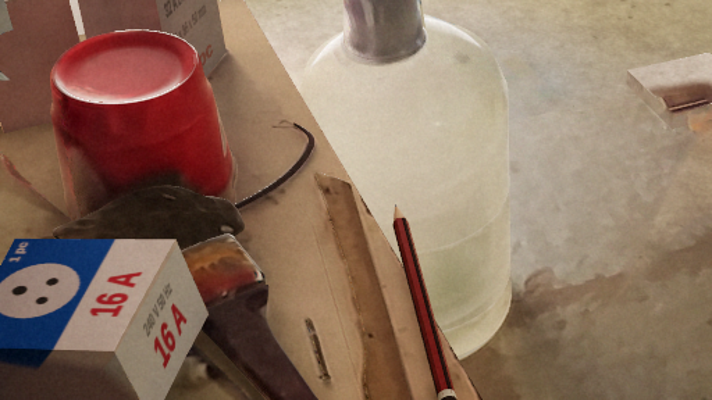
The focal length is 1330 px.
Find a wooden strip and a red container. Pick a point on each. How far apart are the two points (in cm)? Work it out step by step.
Wooden strip: pixel (333, 189), depth: about 70.5 cm
Red container: pixel (141, 117), depth: about 65.0 cm
Difference across the image: about 9.9 cm
Depth difference = 70.5 - 65.0 = 5.5 cm
Distance = sqrt(difference across the image^2 + depth difference^2) = sqrt(9.9^2 + 5.5^2) = 11.3 cm
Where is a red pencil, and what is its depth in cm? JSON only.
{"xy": [405, 239], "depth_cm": 66.2}
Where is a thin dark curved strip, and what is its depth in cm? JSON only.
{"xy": [271, 186], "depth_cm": 71.0}
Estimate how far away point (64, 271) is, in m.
0.572
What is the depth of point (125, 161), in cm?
66.0
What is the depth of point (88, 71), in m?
0.681
